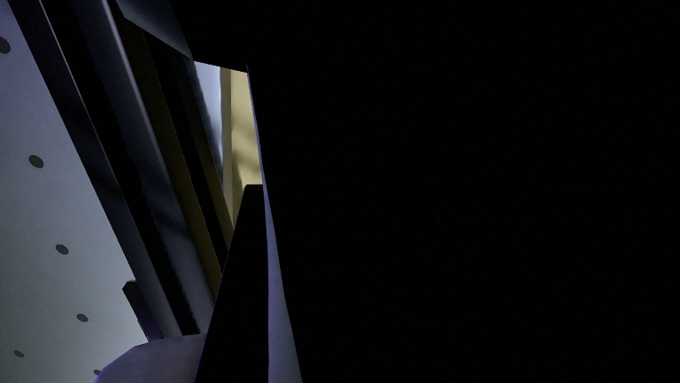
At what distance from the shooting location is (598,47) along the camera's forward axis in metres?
0.062

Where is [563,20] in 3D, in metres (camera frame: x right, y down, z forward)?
(0.026, -0.020, 0.061)

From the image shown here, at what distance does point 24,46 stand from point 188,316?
0.317 ft

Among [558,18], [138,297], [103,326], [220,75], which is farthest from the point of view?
[103,326]

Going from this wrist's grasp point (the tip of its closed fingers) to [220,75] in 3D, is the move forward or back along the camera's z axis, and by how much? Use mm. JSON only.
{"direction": "forward", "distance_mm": 60}

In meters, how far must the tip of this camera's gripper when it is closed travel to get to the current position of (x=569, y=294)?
0.041

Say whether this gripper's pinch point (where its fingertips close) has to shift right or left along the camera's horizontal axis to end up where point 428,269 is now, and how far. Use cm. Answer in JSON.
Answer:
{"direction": "right", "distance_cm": 1.8}

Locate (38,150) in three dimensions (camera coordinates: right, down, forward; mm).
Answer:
(-98, -13, 172)

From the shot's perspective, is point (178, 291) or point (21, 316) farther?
point (21, 316)

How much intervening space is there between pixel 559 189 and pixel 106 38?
97 mm

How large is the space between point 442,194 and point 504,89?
17 millimetres

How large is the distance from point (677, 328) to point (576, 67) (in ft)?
0.157

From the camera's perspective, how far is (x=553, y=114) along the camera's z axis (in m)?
0.068

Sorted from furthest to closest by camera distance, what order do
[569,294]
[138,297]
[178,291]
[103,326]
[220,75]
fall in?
[103,326] > [138,297] > [178,291] > [220,75] > [569,294]

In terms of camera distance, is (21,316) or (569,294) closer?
(569,294)

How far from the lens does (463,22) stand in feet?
0.206

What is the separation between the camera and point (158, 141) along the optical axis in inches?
5.12

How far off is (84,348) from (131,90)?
0.540ft

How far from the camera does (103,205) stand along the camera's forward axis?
0.479 feet

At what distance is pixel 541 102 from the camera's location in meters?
0.067

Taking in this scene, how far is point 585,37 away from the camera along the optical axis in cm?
6.2

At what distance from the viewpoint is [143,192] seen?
151mm

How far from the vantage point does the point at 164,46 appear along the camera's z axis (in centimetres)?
13.1

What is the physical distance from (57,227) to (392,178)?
0.162 meters

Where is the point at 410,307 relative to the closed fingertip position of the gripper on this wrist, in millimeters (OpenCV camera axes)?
(15, 13, 6)

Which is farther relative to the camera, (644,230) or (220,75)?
(220,75)

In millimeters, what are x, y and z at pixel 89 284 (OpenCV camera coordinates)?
(-99, 37, 209)
